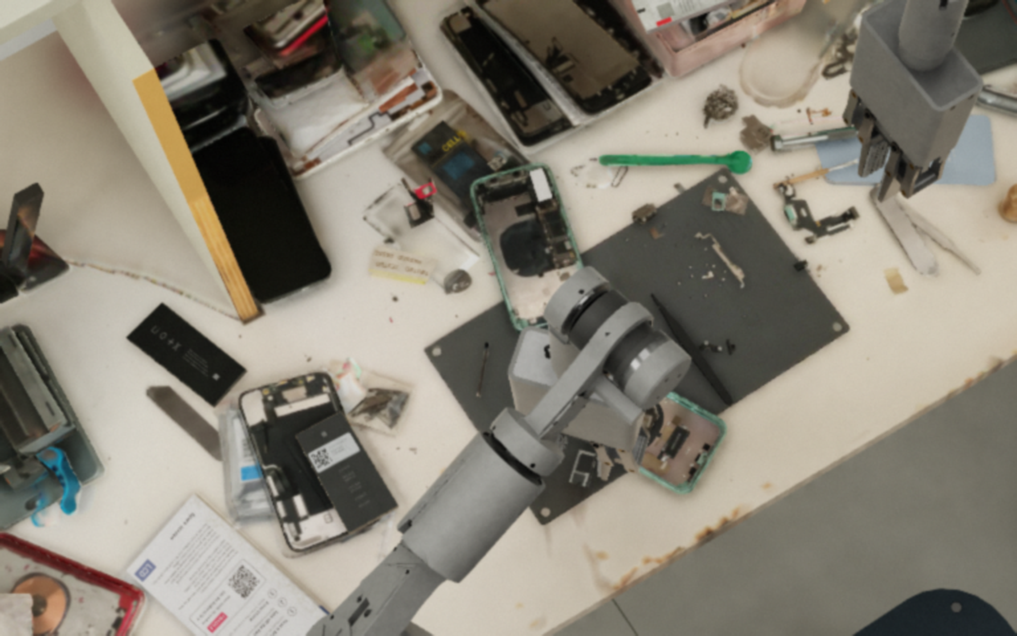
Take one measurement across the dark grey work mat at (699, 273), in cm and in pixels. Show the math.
Physical size ≈ 18.4 cm
Edge pixels: (655, 210), (774, 377)
Size in the image = √((774 - 655)² + (377 - 210)²) = 205 px
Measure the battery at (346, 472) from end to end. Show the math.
Physical size ≈ 9.9 cm
Edge pixels: (319, 422), (374, 522)
Size in the image = √((374 - 319)² + (522 - 422)²) = 114 px
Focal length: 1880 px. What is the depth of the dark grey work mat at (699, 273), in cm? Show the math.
Distance = focal length · physical size / size in the image = 1880 · 18.4 / 205 = 168.7 cm
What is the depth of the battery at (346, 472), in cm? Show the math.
Distance = focal length · physical size / size in the image = 1880 · 9.9 / 114 = 163.3 cm
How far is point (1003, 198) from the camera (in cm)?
165.2
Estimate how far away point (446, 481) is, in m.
1.218
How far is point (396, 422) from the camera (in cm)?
159.2
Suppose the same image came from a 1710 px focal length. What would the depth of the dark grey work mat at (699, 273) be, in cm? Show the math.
Distance = focal length · physical size / size in the image = 1710 · 18.4 / 205 = 153.5 cm
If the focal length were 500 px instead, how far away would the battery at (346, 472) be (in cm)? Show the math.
Distance = focal length · physical size / size in the image = 500 · 9.9 / 114 = 43.4 cm
